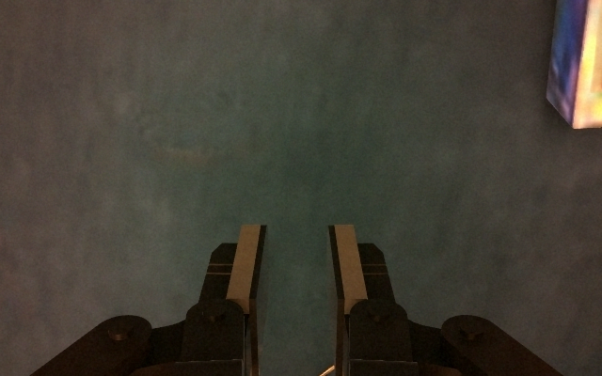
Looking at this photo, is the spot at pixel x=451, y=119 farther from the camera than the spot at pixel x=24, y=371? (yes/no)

no

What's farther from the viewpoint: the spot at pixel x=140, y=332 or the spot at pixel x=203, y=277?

the spot at pixel x=203, y=277

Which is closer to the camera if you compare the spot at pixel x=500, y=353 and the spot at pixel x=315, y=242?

the spot at pixel x=500, y=353

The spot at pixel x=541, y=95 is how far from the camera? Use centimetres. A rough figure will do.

approximately 23 centimeters

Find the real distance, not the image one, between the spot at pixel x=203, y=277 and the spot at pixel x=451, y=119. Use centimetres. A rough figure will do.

approximately 11 centimeters

